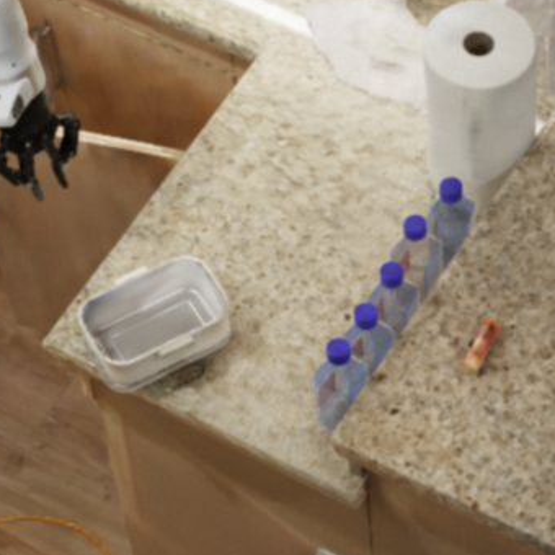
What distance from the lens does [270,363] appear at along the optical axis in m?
3.565

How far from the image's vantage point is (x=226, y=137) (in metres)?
3.784

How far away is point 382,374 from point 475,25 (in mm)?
486

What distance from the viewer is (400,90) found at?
149.99 inches

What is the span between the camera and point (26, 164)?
3553 millimetres

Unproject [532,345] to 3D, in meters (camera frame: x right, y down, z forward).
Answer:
(0.330, 0.088, 3.416)

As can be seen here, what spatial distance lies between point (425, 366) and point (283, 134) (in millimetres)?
523

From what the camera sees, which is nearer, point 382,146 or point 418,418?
point 418,418

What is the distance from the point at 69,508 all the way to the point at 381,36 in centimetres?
106.4

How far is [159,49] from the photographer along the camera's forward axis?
404.3cm

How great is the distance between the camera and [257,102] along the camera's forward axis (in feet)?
12.523

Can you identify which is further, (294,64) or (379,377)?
(294,64)

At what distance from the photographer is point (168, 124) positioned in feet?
13.810

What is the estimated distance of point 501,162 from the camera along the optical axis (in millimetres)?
3583

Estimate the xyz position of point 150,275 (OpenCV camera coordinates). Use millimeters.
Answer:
(-171, -3, 3580)

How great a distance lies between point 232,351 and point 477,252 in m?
0.360

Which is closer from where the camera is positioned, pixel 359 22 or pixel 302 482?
pixel 302 482
